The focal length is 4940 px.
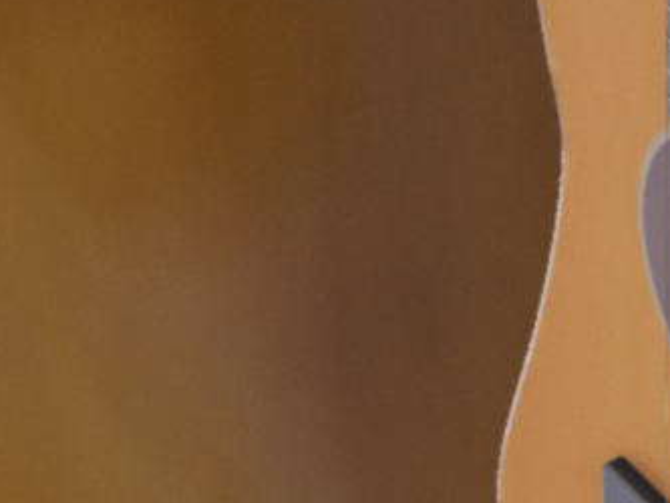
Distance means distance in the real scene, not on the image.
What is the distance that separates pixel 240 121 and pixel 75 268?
0.088 meters

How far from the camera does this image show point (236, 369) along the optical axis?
2.048 meters

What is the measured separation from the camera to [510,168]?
206.5 centimetres

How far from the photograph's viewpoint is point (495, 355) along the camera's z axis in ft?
6.961

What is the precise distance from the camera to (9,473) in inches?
79.35

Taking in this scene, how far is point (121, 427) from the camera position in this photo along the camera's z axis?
2033 millimetres

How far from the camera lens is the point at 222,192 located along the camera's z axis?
199.1 cm

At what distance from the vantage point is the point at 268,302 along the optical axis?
6.683 feet

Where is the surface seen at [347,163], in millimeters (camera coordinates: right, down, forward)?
(5, -36, 2017)

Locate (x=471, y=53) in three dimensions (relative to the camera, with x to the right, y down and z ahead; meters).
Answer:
(0.056, -0.081, 2.018)

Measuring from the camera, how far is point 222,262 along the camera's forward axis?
201.2 centimetres

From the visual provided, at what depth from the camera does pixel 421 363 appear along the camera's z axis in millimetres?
2101

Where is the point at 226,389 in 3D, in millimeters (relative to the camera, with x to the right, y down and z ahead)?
(-45, 57, 2052)
